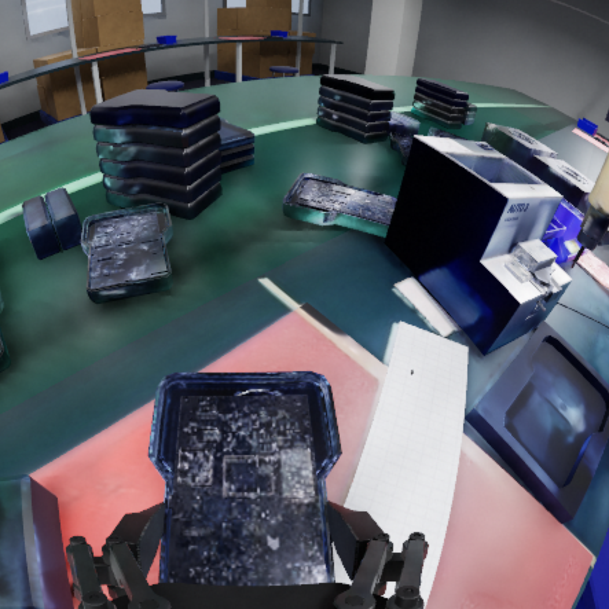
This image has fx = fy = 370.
- The box-shaped machine at pixel (462, 205) — depth?
- 309 mm
- Who is nearer to the camera, the dark rectangular tray at pixel (535, 400) or the spot at pixel (557, 556)?
- The spot at pixel (557, 556)
- The shell at pixel (157, 186) and the box-shaped machine at pixel (462, 205): distance?
- 343 mm
